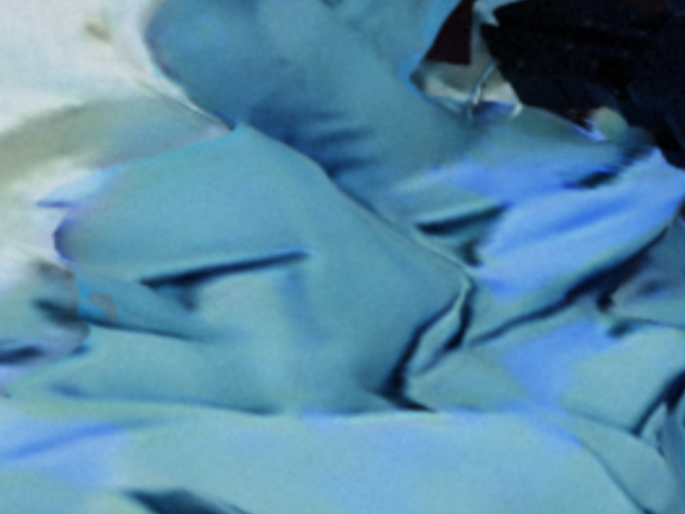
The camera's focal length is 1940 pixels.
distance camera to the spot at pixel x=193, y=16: 102.6 cm
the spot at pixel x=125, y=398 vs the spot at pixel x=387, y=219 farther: the spot at pixel x=387, y=219
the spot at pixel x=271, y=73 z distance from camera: 103.3 cm
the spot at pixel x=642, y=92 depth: 93.1 cm
